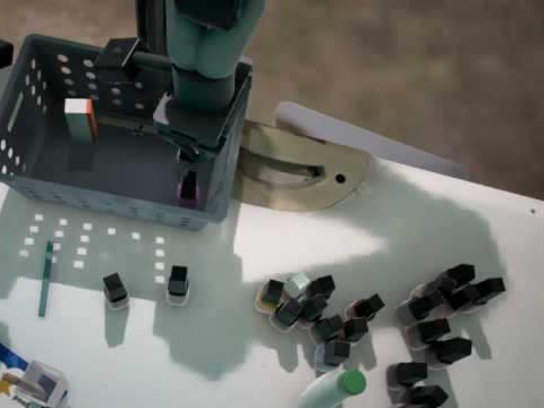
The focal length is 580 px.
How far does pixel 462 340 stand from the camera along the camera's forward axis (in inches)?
25.18

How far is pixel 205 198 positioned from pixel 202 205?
1.1cm

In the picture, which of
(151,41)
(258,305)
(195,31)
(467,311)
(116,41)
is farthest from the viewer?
(151,41)

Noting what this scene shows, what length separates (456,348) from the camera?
63.8cm

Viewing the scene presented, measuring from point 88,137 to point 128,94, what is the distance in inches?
2.99

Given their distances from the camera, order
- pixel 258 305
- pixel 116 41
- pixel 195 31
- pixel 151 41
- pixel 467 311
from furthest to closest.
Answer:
pixel 151 41
pixel 467 311
pixel 258 305
pixel 116 41
pixel 195 31

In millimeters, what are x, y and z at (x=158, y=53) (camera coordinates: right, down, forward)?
(-253, -333, 1275)

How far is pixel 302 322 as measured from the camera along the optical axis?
0.688 metres

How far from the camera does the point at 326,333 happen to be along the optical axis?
652mm

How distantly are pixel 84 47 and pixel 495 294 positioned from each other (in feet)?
1.846

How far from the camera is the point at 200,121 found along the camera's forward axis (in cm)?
53.5

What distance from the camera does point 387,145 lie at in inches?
52.43

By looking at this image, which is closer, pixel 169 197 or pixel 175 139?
pixel 175 139

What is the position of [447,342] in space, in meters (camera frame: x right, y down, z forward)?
(0.197, 0.156, 0.662)

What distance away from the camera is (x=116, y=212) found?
2.288 feet

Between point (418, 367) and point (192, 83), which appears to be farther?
point (418, 367)

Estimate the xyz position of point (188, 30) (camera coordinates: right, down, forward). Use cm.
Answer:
(-7.0, -14.5, 48.1)

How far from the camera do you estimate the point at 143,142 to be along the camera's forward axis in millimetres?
763

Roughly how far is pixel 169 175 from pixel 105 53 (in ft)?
0.745

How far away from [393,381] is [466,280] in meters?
0.149

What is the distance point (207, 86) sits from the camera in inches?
19.80

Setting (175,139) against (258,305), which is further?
(258,305)

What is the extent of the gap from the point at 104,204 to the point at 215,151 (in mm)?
184
